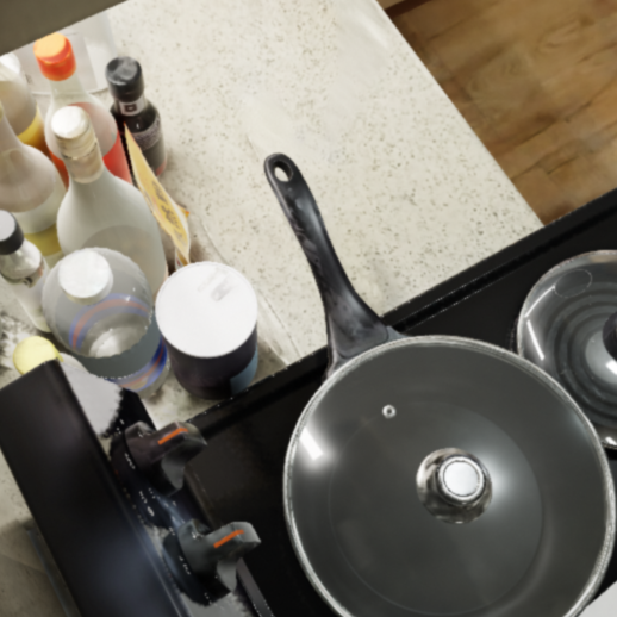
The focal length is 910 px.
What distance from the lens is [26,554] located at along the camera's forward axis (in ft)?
2.560

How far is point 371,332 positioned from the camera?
0.785m

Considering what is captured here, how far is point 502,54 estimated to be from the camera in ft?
6.917

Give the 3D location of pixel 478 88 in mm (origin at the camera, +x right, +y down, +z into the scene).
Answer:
(379, -491, 2071)

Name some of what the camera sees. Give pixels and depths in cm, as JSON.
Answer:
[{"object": "dark container", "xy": [220, 344], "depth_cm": 75.6}, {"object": "small bottle", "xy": [8, 237], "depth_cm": 71.4}, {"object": "dark frying pan", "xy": [367, 326], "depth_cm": 78.7}]

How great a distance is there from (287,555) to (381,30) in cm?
60.3

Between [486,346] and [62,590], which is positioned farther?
[62,590]

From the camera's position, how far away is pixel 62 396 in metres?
0.527

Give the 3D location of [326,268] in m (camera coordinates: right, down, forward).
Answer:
(0.016, -0.034, 0.791)

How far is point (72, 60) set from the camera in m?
0.734

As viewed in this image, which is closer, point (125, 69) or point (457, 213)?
point (125, 69)

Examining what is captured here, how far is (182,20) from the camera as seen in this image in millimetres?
1043

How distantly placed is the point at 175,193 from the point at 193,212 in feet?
0.097

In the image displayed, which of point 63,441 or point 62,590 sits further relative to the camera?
point 62,590

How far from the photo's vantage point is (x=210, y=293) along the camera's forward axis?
2.531 feet

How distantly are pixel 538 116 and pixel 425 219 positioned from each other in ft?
3.940

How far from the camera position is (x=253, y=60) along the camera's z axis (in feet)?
3.372

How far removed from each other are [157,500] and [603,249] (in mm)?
545
